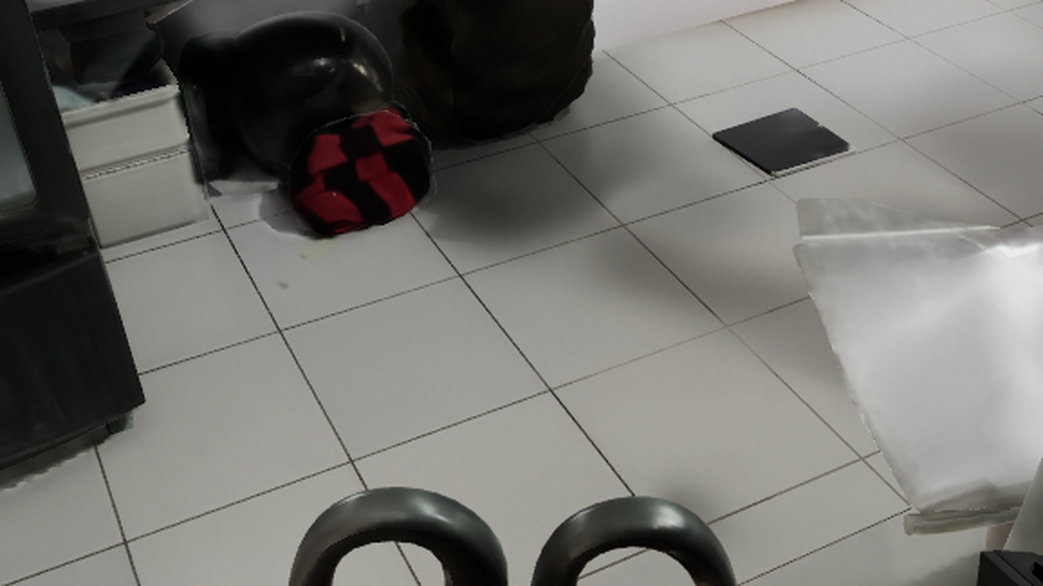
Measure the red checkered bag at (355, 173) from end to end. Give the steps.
True size: about 24.9 cm
Endpoints: (288, 190), (431, 155)
Size in the image = sqrt((431 - 288)^2 + (190 - 155)^2) = 147 px
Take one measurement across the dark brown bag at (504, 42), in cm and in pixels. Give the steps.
True size: about 37.1 cm
Endpoints: (397, 48), (595, 37)
Size in the image = sqrt((595 - 397)^2 + (48 - 37)^2) = 198 px
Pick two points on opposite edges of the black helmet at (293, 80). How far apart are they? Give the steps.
True size: about 26.9 cm
Endpoints: (245, 113), (369, 30)
Size in the image = sqrt((369 - 245)^2 + (113 - 30)^2) = 149 px
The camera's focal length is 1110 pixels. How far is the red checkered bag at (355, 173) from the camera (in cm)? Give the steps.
Depth = focal length * true size / size in the image = 1110 * 24.9 / 147 = 188.0 cm
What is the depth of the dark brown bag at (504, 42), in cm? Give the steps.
Depth = focal length * true size / size in the image = 1110 * 37.1 / 198 = 208.0 cm
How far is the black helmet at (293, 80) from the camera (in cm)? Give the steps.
Depth = focal length * true size / size in the image = 1110 * 26.9 / 149 = 200.4 cm
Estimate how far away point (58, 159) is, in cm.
124.5
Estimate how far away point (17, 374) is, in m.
1.348
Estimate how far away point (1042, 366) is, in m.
0.336
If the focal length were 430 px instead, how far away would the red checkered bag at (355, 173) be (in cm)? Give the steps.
Depth = focal length * true size / size in the image = 430 * 24.9 / 147 = 72.8 cm
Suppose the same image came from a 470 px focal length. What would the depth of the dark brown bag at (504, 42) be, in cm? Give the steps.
Depth = focal length * true size / size in the image = 470 * 37.1 / 198 = 88.1 cm
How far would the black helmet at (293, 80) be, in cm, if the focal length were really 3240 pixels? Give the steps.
Depth = focal length * true size / size in the image = 3240 * 26.9 / 149 = 584.9 cm
